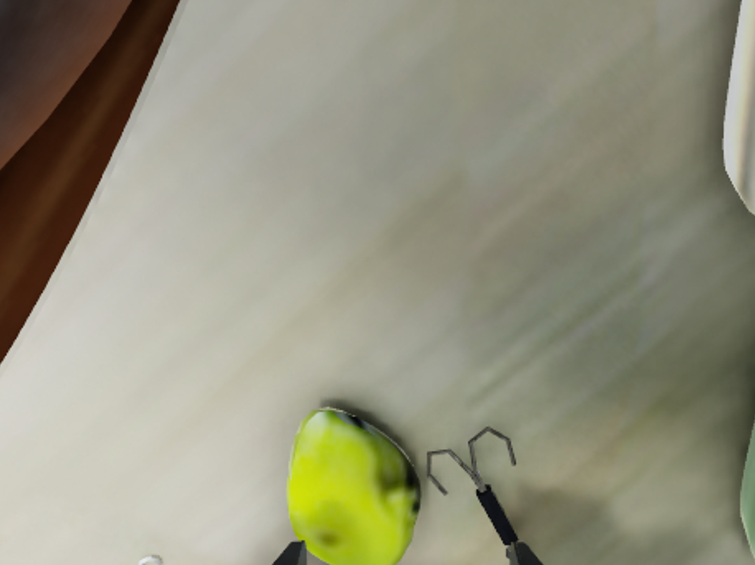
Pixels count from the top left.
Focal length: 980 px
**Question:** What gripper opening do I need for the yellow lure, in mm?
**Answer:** Around 23 mm across.

